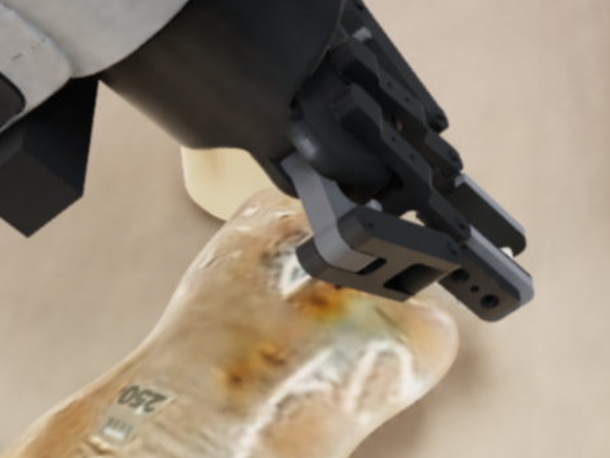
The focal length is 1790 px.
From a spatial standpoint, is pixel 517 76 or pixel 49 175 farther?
pixel 517 76

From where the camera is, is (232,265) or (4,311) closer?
(232,265)

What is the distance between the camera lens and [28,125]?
0.54 m

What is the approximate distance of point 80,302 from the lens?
734 millimetres

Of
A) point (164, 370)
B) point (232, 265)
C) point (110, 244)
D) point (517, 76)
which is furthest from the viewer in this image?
point (517, 76)

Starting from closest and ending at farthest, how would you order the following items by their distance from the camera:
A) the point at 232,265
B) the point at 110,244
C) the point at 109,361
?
the point at 232,265, the point at 109,361, the point at 110,244

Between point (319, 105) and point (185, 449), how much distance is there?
0.382 ft

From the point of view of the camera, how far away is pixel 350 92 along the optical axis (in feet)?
1.83

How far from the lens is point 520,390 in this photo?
2.233 ft

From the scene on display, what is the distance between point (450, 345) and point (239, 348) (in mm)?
72

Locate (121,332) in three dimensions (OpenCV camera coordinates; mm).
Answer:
(-74, 41, 718)

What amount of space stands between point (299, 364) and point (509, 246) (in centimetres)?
9.2

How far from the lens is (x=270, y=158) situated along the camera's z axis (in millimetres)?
546

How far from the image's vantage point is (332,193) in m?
0.55

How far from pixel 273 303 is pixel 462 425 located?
0.328 ft

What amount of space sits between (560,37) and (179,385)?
363 millimetres

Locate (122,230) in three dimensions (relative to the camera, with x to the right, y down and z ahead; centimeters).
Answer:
(-7.8, 0.1, 77.0)

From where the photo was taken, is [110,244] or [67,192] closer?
[67,192]

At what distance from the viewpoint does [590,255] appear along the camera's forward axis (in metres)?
0.74

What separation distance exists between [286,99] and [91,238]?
25.1cm

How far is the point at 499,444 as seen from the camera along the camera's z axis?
2.161 ft

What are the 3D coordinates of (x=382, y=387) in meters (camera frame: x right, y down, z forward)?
(0.026, 0.052, 0.592)

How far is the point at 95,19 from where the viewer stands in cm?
50.5
